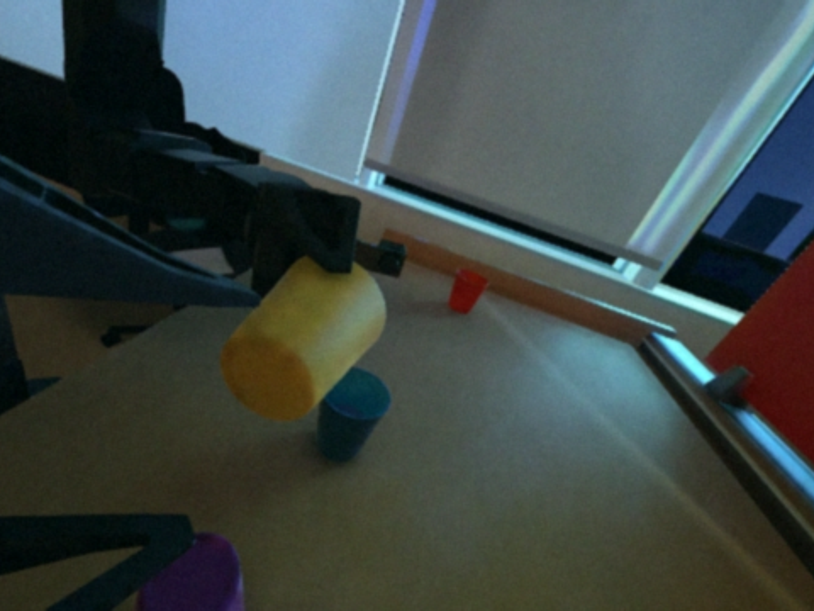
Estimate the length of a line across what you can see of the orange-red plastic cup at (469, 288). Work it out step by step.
True size ≈ 10.6 cm
Endpoints: (462, 313), (474, 271)
Size in the image = sqrt((474 - 462)^2 + (313 - 271)^2) = 44 px
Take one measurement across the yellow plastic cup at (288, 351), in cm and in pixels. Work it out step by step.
True size ≈ 10.2 cm
Endpoints: (241, 403), (364, 269)
Size in the image = sqrt((364 - 241)^2 + (403 - 269)^2) = 182 px
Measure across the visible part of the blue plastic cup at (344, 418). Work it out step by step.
True size ≈ 10.0 cm
Endpoints: (322, 453), (373, 375)
Size in the image = sqrt((373 - 322)^2 + (453 - 375)^2) = 93 px
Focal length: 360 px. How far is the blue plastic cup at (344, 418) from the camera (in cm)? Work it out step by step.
Depth = focal length * true size / size in the image = 360 * 10.0 / 93 = 38.7 cm
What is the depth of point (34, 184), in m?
0.095
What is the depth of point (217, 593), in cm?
20.4
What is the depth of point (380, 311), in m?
0.227
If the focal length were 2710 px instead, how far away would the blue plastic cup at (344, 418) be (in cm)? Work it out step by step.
Depth = focal length * true size / size in the image = 2710 * 10.0 / 93 = 291.4 cm
